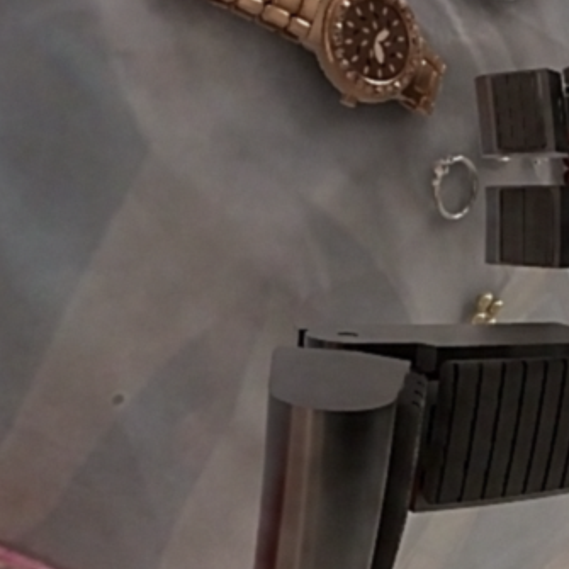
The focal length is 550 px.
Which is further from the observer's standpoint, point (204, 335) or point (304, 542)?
point (204, 335)

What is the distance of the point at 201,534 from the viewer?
6.60 inches

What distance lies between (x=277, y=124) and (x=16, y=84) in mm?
64

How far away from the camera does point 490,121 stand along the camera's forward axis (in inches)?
5.69

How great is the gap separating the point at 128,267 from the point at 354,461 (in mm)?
93

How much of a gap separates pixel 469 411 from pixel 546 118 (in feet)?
0.33

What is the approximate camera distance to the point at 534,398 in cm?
7.3

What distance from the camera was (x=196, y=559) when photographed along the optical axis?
17.1cm

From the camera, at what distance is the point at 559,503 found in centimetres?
31.0

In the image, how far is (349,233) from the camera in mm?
156

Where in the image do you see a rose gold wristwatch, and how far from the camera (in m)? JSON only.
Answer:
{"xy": [347, 17], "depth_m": 0.123}

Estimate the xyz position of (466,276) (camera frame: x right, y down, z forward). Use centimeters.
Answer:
(6.4, -0.3, 18.7)

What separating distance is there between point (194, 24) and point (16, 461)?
0.12 meters

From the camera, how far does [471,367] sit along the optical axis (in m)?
0.07

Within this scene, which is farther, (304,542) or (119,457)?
(119,457)

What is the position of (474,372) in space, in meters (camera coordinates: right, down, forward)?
(0.026, 0.012, 0.071)

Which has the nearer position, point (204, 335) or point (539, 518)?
point (204, 335)

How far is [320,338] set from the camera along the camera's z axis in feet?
0.25
